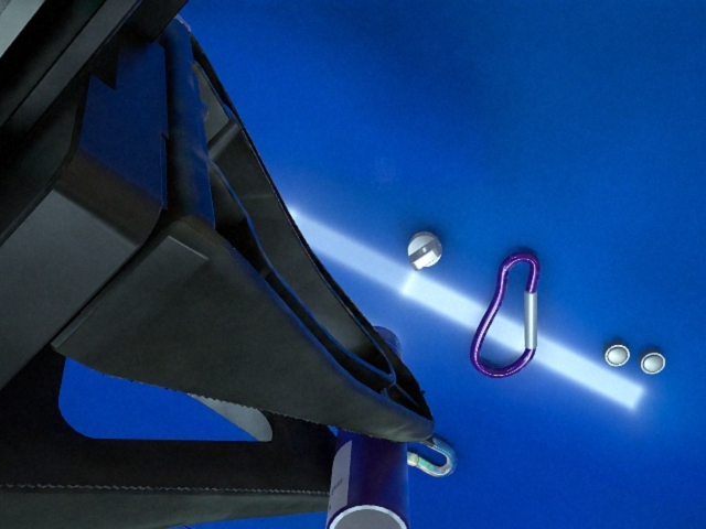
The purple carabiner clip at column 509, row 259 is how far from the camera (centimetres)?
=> about 24.0 cm
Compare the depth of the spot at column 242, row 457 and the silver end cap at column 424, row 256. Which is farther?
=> the silver end cap at column 424, row 256
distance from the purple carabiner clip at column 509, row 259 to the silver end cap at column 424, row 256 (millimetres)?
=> about 30 mm
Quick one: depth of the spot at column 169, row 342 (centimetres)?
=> about 7.6 cm
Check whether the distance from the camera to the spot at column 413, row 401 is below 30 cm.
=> yes
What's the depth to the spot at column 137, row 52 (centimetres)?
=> about 9.2 cm
